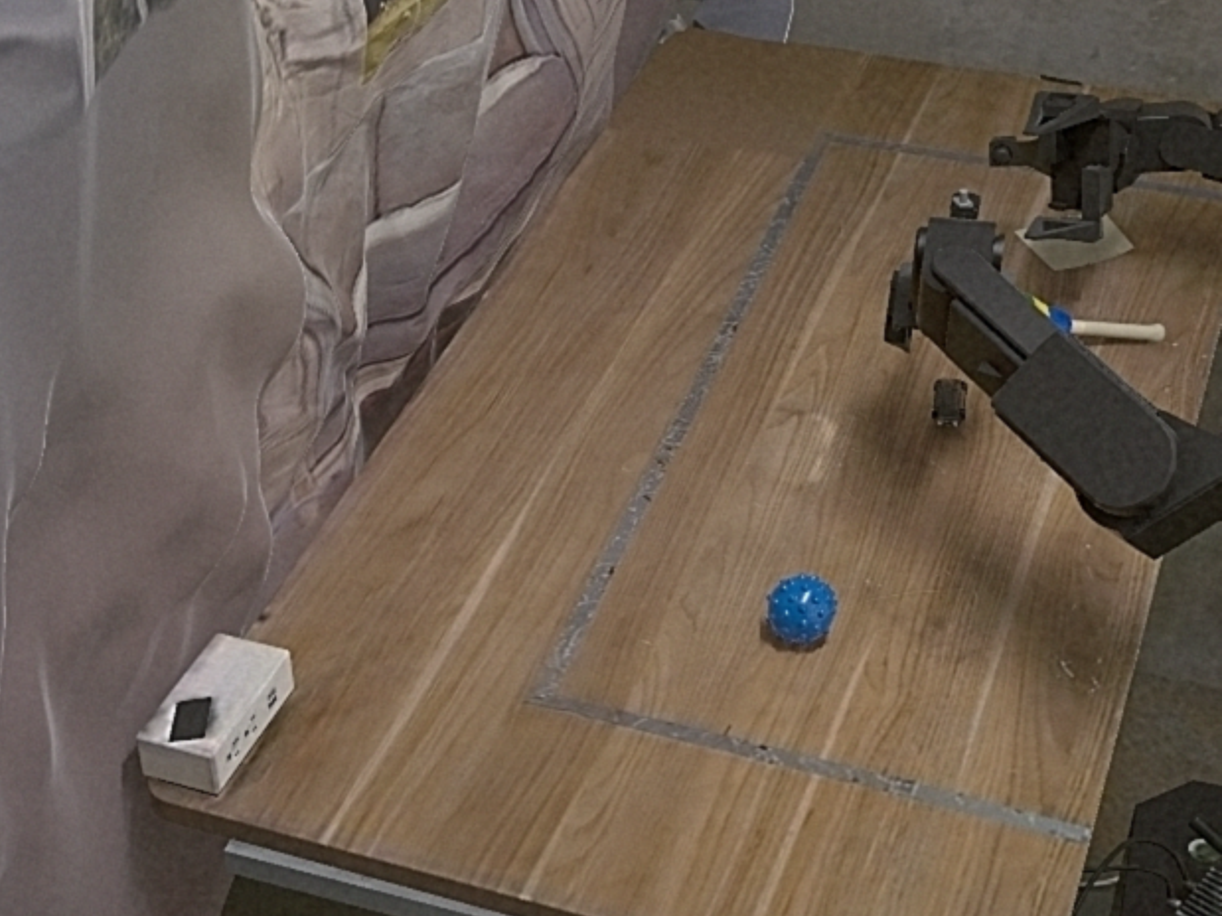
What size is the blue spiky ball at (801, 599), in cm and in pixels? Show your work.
Actual size ~ 6.1 cm
Opposite edges: (801, 574), (801, 645)
Apparent size = 645 - 574 = 71 px
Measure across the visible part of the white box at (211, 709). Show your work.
Actual size ~ 8.1 cm
Opposite edges: (177, 685), (257, 742)
Apparent size = sqrt((257 - 177)**2 + (742 - 685)**2) = 98 px
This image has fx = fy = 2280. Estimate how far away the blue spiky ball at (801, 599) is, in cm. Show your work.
Depth = focal length * actual size / apparent size = 2280 * 6.1 / 71 = 195.9 cm
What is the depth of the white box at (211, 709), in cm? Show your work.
Depth = focal length * actual size / apparent size = 2280 * 8.1 / 98 = 188.4 cm
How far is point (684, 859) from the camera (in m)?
1.78
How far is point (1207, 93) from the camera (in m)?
2.70
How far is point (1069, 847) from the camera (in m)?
1.78
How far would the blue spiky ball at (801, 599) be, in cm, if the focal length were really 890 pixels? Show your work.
Depth = focal length * actual size / apparent size = 890 * 6.1 / 71 = 76.5 cm
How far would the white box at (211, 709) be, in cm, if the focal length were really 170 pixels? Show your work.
Depth = focal length * actual size / apparent size = 170 * 8.1 / 98 = 14.1 cm
